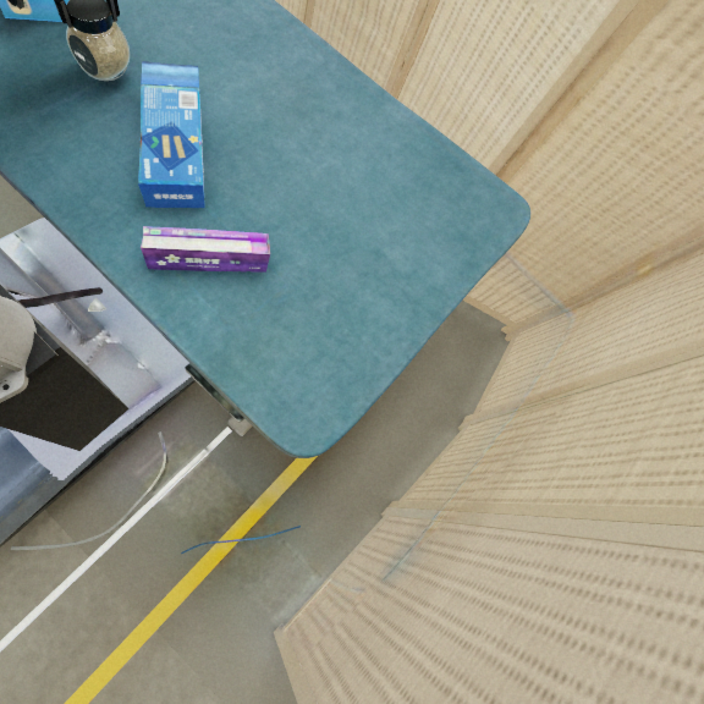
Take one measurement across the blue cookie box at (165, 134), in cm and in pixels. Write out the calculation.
True span ≈ 9.7 cm
Opposite edges: (140, 134), (201, 134)
Apparent span = 201 - 140 = 61 px
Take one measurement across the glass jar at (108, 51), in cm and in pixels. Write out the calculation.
True span ≈ 10.0 cm
Opposite edges: (72, 54), (129, 50)
Apparent span = √((129 - 72)² + (54 - 50)²) = 57 px
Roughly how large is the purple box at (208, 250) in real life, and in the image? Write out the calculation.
True span ≈ 18.8 cm
Opposite edges: (140, 247), (269, 253)
Apparent span = √((269 - 140)² + (253 - 247)²) = 129 px
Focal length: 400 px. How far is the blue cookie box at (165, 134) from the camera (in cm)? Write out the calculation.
Depth = focal length · true span / apparent span = 400 · 9.7 / 61 = 63.6 cm
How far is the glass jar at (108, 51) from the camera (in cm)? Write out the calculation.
Depth = focal length · true span / apparent span = 400 · 10.0 / 57 = 70.2 cm
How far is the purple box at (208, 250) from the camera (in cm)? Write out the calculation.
Depth = focal length · true span / apparent span = 400 · 18.8 / 129 = 58.3 cm
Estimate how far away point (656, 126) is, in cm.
88.1
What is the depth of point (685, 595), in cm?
40.9
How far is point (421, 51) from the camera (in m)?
1.212
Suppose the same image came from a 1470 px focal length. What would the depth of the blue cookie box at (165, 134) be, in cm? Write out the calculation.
Depth = focal length · true span / apparent span = 1470 · 9.7 / 61 = 233.8 cm
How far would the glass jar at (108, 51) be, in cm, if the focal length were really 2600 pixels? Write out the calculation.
Depth = focal length · true span / apparent span = 2600 · 10.0 / 57 = 456.1 cm
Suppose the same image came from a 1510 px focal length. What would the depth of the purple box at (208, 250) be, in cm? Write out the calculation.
Depth = focal length · true span / apparent span = 1510 · 18.8 / 129 = 220.1 cm
